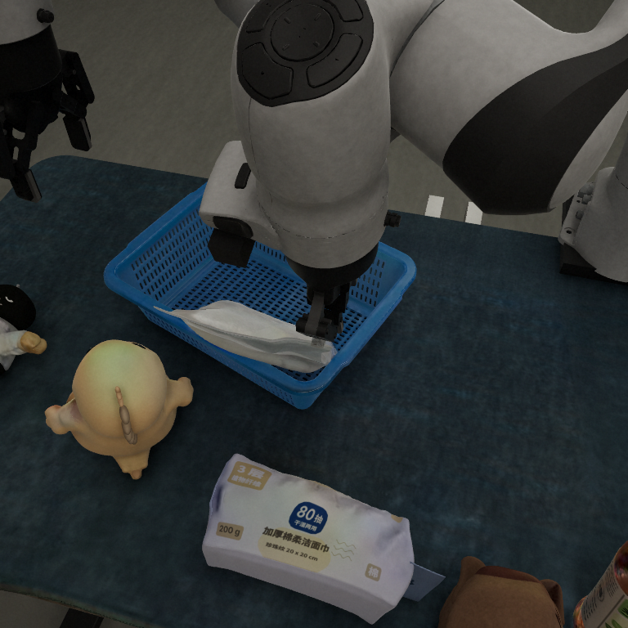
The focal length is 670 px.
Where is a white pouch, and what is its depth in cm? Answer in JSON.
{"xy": [280, 343], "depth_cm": 68.1}
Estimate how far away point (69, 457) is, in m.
0.824
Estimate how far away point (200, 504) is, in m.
0.784
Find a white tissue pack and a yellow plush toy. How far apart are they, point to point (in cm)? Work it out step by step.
White tissue pack: at (335, 557), depth ≈ 62.4 cm
Yellow plush toy: at (118, 406), depth ≈ 67.2 cm
Offset in the image plane ≈ 25.3 cm
Depth offset = 67.2 − 62.4 = 4.8 cm
Distance = √(offset in the image plane² + depth offset²) = √(25.3² + 4.8²) = 25.8 cm
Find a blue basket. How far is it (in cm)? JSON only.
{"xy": [123, 271], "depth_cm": 89.8}
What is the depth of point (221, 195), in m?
0.470
